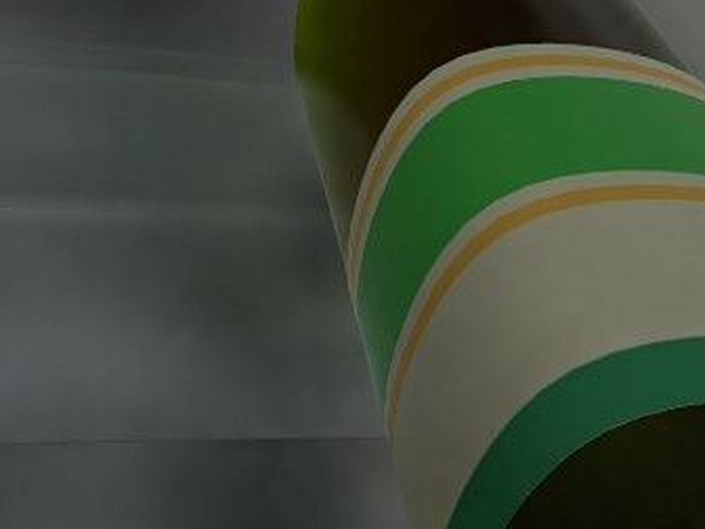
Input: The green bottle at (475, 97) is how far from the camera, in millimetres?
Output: I'd estimate 227 mm.
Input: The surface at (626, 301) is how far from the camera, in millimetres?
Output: I'd estimate 174 mm.
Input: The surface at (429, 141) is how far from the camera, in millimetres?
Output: I'd estimate 228 mm.
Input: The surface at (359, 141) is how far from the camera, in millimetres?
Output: I'd estimate 265 mm.
